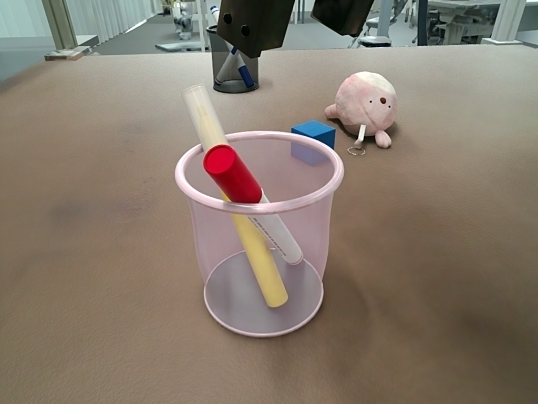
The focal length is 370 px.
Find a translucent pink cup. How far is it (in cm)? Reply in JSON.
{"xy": [271, 240], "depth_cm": 17.9}
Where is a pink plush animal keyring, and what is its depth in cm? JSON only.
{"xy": [368, 93], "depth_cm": 43.6}
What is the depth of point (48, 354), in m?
0.213
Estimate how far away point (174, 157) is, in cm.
42.8
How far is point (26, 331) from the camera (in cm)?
22.7
